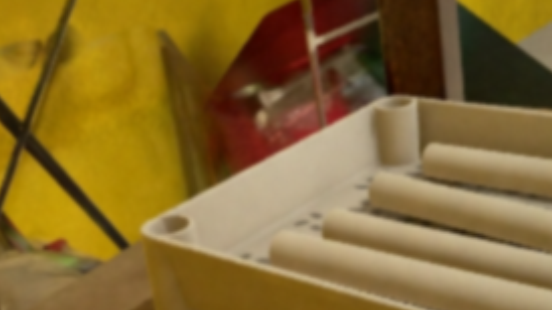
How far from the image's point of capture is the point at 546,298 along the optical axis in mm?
365

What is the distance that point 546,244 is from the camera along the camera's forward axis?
0.426 metres

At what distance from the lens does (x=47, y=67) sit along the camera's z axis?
52.87 inches

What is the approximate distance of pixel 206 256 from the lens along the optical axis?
0.397 metres

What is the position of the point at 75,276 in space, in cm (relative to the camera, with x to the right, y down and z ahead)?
(-28.7, 17.5, 145.6)

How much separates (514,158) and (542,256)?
0.342 feet

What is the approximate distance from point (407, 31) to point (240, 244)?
0.250 metres

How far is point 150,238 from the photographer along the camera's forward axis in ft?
1.367

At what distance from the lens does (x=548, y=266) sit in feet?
1.276

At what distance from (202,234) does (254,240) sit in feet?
0.108

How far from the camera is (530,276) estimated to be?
39.2 cm

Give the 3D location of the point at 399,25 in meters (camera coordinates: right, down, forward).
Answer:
(0.079, -0.083, 0.668)

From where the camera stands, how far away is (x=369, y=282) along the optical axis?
408 mm

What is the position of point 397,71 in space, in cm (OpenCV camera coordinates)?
(7.9, -5.4, 68.1)

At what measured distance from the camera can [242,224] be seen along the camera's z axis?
0.472m
